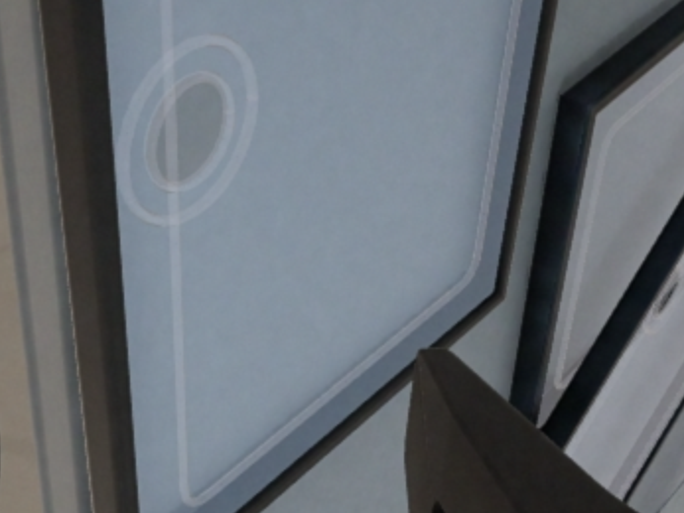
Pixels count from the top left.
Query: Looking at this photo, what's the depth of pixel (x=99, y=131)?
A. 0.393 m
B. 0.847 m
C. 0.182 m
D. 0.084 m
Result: C
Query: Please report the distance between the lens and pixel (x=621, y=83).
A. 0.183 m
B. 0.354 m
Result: B
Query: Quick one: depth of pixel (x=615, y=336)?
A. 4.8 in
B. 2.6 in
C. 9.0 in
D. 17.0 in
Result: D
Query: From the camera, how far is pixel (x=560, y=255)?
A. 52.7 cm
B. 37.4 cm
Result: B
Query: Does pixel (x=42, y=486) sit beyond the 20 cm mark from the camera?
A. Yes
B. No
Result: A
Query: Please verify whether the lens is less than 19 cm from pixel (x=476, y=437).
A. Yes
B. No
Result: A
